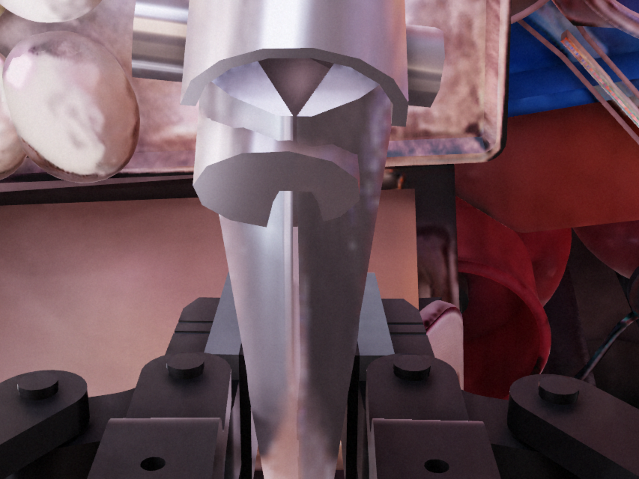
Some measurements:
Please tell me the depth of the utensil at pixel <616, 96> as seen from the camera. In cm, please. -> About 57.7 cm.
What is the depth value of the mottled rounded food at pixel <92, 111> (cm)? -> Its depth is about 49.6 cm.
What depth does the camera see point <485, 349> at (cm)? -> Approximately 100.4 cm.
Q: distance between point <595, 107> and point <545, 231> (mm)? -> About 356 mm apart.
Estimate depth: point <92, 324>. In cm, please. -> Around 49.6 cm.
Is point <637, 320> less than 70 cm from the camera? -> Nope.
